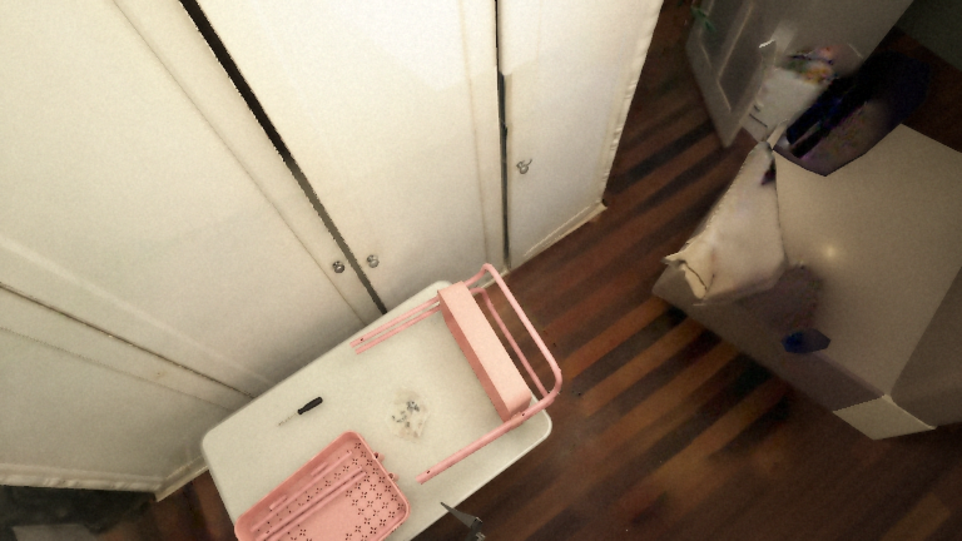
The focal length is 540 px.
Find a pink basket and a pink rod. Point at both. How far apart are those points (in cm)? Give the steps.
Pink basket: at (500, 377), depth ≈ 139.0 cm
Pink rod: at (451, 457), depth ≈ 140.7 cm
Gap across the image ≈ 24.9 cm
Depth gap = 140.7 - 139.0 = 1.7 cm
Total distance = √(gap across the image² + depth gap²) = √(24.9² + 1.7²) = 25.0 cm
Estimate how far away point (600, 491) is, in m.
2.16
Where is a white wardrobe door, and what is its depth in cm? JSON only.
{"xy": [550, 61], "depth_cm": 140.1}
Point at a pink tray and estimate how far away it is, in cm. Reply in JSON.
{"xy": [340, 517], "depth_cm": 150.1}
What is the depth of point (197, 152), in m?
1.01
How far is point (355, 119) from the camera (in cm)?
114.7
